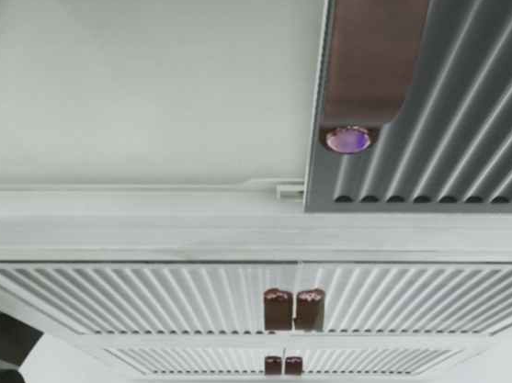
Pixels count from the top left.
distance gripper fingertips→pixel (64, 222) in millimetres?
171 millimetres
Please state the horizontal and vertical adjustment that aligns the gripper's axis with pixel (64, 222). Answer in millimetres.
left 105 millimetres and down 45 millimetres
